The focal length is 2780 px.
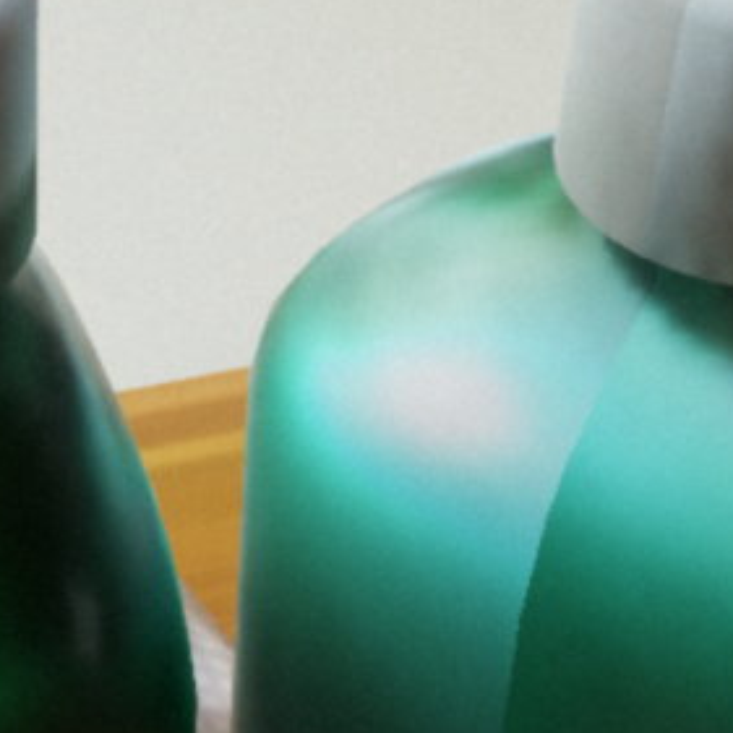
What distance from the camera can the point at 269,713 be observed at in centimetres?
26.0

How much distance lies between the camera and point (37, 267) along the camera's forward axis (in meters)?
0.225

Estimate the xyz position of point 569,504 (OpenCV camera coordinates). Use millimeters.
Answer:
(16, 11, 220)

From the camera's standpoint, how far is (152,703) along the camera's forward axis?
8.09 inches

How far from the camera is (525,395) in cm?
22.2

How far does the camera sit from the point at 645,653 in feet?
0.723

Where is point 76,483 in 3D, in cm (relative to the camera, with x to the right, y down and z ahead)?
(-2.1, 0.9, 20.6)

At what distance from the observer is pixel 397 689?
0.795 ft

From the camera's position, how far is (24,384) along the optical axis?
0.207 m

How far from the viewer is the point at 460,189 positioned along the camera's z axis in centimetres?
23.8

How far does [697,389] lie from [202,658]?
208mm

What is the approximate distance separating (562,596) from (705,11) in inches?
2.00

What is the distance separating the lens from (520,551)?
0.736ft

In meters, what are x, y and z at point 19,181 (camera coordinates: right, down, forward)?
(-0.025, -0.013, 0.200)
